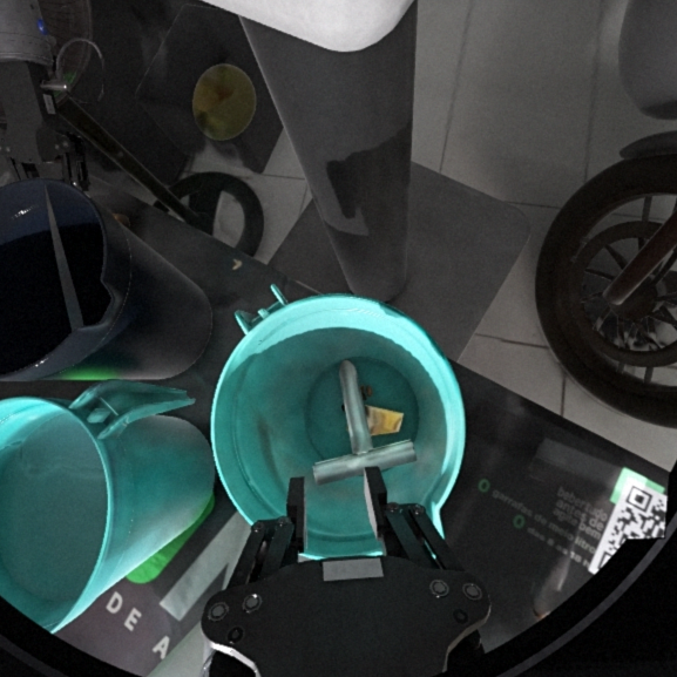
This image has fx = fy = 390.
Estimate how far from the lens the surface at (432, 512) is. No need to be exact.
Answer: 0.23 m
Tell me how far into the scene the surface at (185, 216) sits, measured from the camera. No need to be exact.
Answer: 1.10 m
What's the distance to the surface at (385, 466) from the camera position? No need to be exact.
Answer: 0.33 m
Say whether the surface at (333, 178) is located less than 0.6 m from the camera that shot this.
Answer: yes
Report the point-to-point distance between the surface at (344, 603) and the surface at (244, 11). No need to be exact.
Answer: 0.29 m
camera to the surface at (398, 180) distance pls
No need to be exact.
Answer: 0.42 m
Depth to the surface at (244, 11), please. No need to be exact.
Answer: 0.21 m
